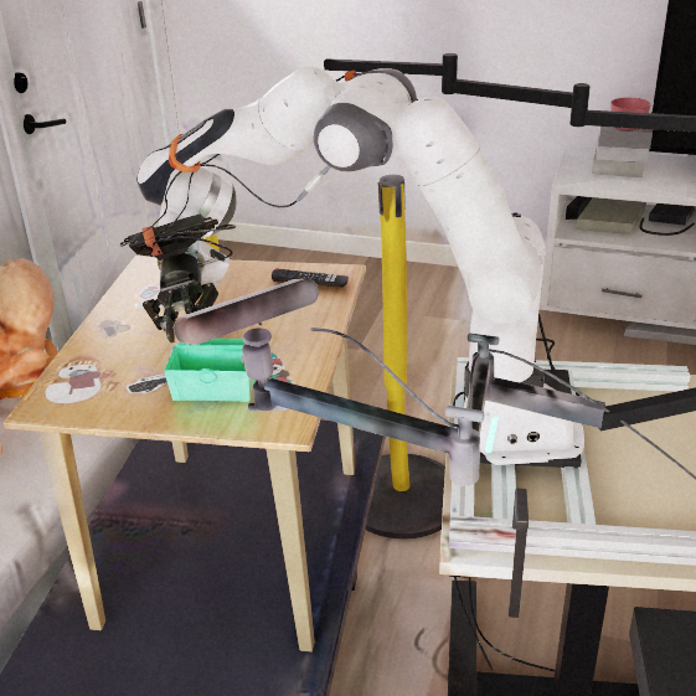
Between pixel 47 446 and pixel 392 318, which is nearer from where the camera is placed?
pixel 47 446

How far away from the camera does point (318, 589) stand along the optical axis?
1.788m

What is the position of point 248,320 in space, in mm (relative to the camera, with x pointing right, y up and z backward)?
(-107, 29, -970)

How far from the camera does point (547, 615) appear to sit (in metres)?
2.291

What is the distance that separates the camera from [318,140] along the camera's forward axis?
4.454 feet

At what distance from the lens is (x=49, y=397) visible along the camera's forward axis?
4.879ft

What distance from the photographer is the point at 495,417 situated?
5.043ft

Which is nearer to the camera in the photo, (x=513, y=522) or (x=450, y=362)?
(x=513, y=522)

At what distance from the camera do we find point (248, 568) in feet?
6.045

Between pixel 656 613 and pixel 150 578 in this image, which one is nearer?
pixel 150 578

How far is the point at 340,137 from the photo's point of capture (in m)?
1.328

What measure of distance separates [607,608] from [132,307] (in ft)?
4.684

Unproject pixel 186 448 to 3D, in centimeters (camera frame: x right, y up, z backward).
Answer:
(-38.5, -24.0, -214.2)

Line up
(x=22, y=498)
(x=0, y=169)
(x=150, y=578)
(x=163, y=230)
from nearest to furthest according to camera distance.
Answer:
(x=163, y=230)
(x=150, y=578)
(x=22, y=498)
(x=0, y=169)

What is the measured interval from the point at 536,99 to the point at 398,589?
1.310m

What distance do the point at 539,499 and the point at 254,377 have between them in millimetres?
726

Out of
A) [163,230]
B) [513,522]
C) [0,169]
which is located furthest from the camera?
[0,169]

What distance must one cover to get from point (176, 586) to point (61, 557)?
1.529 feet

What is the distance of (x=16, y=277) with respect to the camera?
91.71 inches

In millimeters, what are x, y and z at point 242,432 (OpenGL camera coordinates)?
(-163, -130, -1389)

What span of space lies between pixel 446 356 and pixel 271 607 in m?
1.719

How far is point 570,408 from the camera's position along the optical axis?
1.114 m

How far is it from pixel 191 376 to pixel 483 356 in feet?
1.710
